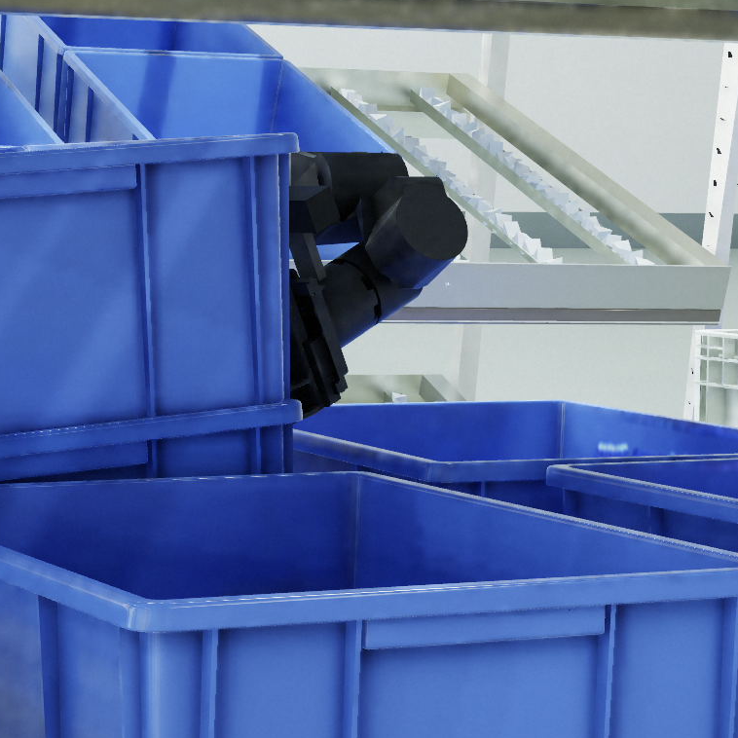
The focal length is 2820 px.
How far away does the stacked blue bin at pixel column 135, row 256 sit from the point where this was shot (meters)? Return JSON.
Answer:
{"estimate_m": 1.80}
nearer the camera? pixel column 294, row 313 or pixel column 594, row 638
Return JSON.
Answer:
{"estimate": "pixel column 594, row 638"}
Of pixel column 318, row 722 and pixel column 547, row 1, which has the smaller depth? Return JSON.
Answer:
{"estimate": "pixel column 318, row 722"}
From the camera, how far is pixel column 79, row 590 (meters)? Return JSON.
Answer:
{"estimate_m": 1.34}
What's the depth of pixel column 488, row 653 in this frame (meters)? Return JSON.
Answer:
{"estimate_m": 1.37}
